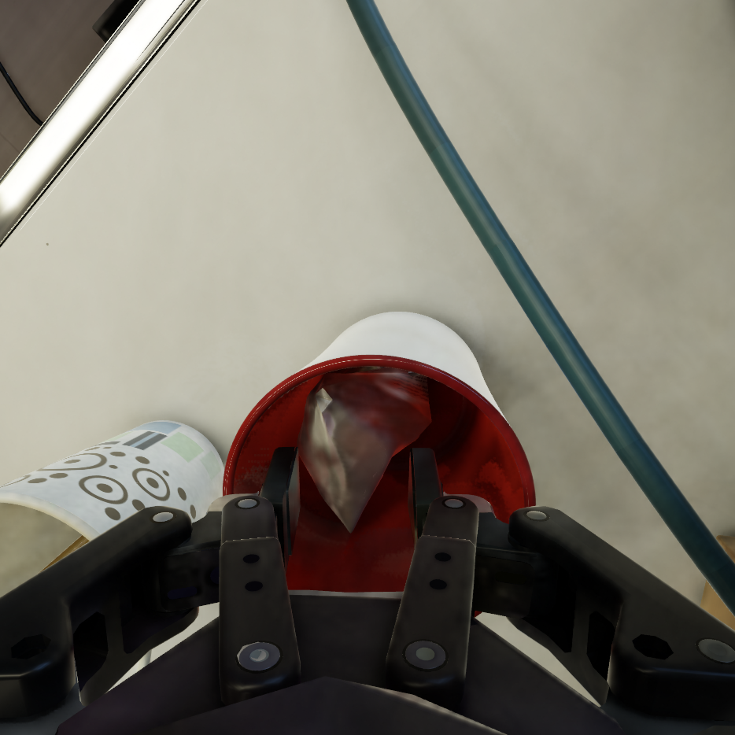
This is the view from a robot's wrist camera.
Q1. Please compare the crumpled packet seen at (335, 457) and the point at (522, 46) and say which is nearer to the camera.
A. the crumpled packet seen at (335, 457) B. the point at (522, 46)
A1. A

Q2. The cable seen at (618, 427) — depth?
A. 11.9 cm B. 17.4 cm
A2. B

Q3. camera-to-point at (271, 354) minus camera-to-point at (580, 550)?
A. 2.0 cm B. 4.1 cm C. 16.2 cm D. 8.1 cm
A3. C

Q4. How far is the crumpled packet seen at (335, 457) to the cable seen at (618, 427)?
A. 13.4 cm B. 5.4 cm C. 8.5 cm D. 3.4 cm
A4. C

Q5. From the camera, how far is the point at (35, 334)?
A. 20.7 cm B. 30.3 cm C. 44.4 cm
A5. B

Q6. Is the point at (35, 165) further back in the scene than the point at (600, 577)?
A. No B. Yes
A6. B

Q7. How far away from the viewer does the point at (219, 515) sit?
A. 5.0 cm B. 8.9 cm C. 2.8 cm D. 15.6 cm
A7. D

